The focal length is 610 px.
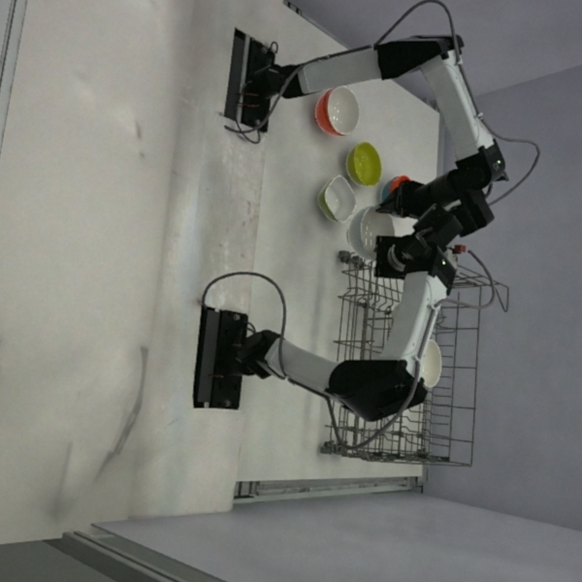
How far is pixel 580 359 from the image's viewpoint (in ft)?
5.06

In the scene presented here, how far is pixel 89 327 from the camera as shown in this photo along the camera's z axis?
41.39 inches

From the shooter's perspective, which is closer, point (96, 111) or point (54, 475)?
point (54, 475)

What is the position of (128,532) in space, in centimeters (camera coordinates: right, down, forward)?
(-26.3, 39.1, 99.7)

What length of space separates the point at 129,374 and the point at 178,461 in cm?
19.8

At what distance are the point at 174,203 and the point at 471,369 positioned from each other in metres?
1.00

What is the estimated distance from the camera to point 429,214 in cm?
109.7

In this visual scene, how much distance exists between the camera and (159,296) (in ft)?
3.79

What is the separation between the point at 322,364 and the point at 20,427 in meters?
0.49

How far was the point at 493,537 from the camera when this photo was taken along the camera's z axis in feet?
4.17

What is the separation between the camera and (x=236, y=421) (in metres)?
1.25

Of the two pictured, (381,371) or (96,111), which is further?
(96,111)

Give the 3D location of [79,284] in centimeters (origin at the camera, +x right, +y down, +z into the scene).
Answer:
(-36.0, -1.1, 104.2)

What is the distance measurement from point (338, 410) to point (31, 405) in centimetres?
75.4

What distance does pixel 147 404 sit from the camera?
112.5 centimetres

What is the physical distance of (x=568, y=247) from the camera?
5.289ft

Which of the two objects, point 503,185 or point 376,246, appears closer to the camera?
point 376,246
